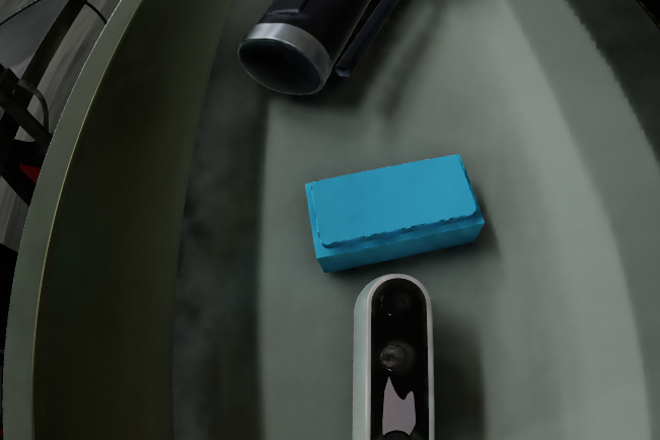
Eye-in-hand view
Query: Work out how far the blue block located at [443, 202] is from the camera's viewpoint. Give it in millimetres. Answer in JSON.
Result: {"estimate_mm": 139}
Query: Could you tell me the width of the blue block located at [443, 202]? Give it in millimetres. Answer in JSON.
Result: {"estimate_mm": 36}
